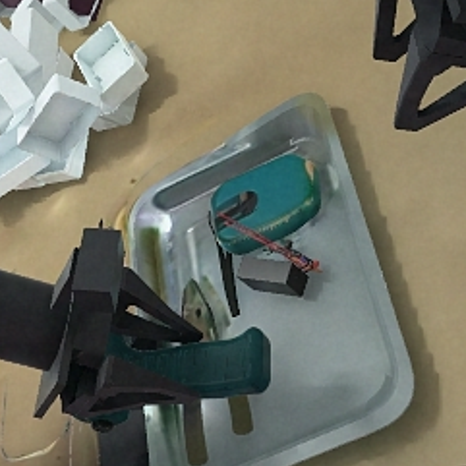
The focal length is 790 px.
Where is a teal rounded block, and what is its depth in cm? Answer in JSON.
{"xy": [292, 194], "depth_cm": 63.8}
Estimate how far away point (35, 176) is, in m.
0.850
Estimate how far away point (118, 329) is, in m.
0.570
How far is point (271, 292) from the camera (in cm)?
63.2
